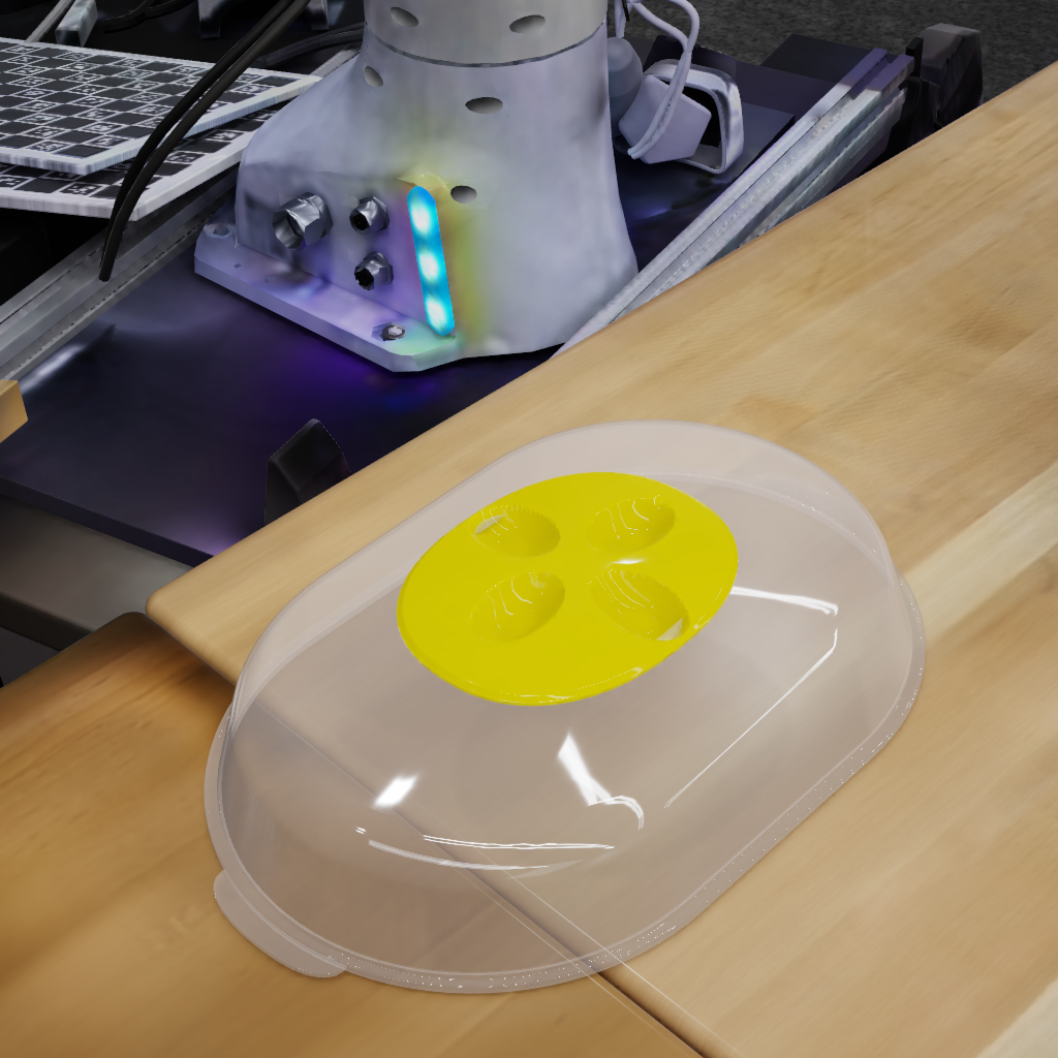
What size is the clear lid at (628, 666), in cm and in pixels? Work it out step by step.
Physical size ≈ 22.8 cm
Opposite edges: (236, 928), (865, 509)
Size in the image = √((865 − 236)² + (928 − 509)²) = 756 px
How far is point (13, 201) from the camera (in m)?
0.943
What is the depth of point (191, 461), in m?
0.904
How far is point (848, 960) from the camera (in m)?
0.548
